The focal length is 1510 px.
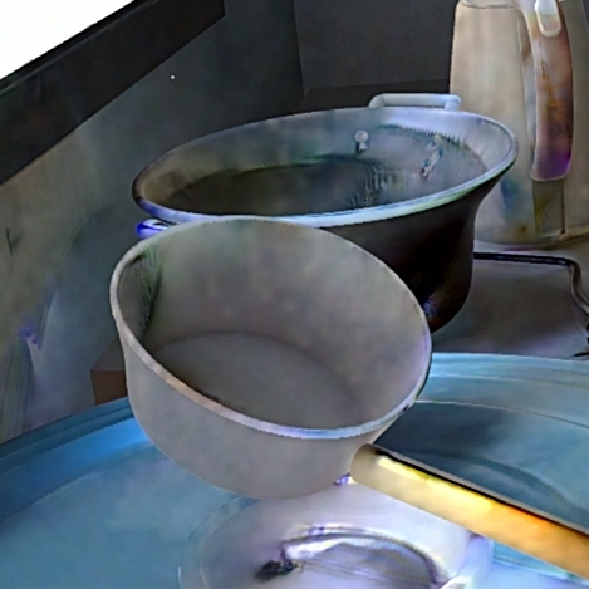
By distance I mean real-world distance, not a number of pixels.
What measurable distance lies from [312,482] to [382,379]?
91mm

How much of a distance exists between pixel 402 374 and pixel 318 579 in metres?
0.140

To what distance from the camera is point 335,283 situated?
3.014 ft

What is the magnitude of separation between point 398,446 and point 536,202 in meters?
0.591

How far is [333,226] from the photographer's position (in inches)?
45.31

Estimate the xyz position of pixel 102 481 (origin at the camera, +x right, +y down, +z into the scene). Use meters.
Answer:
(-0.115, 0.112, 0.896)

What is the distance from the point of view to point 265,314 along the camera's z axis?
937mm

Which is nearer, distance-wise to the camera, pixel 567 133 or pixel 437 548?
pixel 437 548

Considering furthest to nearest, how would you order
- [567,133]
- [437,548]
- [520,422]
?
[567,133] → [520,422] → [437,548]

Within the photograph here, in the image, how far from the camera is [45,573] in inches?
31.49

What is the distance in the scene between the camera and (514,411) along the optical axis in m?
0.929

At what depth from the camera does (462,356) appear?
106.7 cm

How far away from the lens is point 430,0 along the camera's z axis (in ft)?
6.891

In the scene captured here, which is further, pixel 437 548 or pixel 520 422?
pixel 520 422

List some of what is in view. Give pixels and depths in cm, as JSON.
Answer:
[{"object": "small pot", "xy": [248, 337], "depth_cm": 94.0}]

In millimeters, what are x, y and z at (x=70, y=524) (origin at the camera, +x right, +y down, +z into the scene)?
(-127, 130, 848)

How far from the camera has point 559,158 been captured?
4.538 feet

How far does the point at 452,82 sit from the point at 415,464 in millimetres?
736
